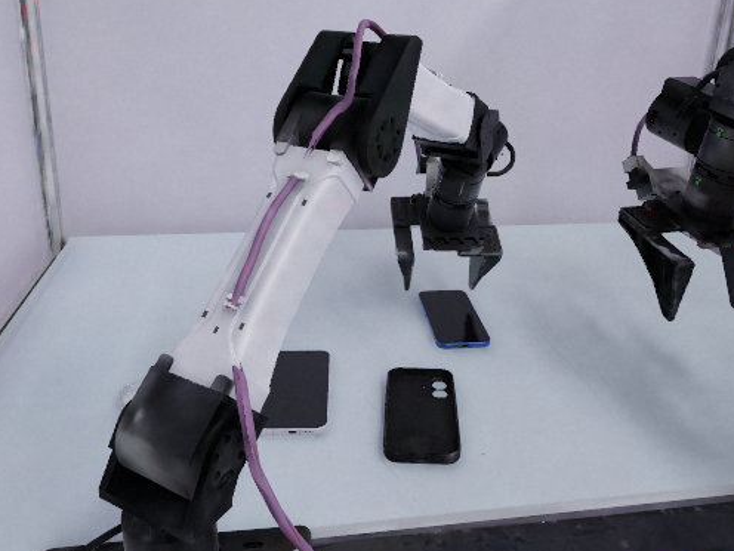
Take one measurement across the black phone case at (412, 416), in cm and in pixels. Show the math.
Real span ~ 7.8 cm
Opposite edges: (384, 416), (458, 416)
Span in the image = 458 - 384 = 74 px
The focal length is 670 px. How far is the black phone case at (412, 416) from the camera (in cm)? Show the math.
Depth = focal length * real span / span in the image = 670 * 7.8 / 74 = 70.6 cm
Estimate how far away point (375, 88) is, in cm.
52.8
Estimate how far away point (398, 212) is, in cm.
90.5
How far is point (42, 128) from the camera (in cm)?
107.8
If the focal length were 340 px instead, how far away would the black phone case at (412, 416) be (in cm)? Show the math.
Depth = focal length * real span / span in the image = 340 * 7.8 / 74 = 35.8 cm
